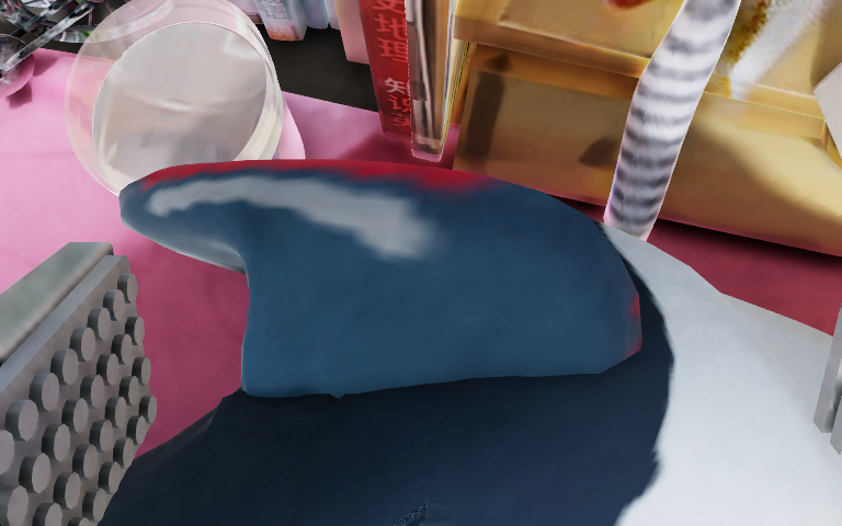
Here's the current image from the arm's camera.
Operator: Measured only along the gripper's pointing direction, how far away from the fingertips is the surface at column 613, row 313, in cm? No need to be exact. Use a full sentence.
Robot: The surface at column 613, row 313 lies ahead of the gripper tips, along the gripper axis, by 1 cm.
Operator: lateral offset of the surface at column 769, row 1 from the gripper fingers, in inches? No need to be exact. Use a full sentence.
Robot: I need to move sideways to line up with the surface at column 769, row 1, and the move is 3 in right.
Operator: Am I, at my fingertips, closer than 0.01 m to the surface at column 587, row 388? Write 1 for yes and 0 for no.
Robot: 0
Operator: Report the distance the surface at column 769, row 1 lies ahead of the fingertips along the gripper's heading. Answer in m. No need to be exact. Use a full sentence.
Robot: In the gripper's forward direction, the gap from the tips to the surface at column 769, row 1 measures 0.09 m.
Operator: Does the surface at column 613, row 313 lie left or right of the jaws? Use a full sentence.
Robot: With respect to the fingers, the surface at column 613, row 313 is located on the right.
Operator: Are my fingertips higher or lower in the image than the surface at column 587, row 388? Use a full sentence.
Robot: The fingertips are higher in the image.
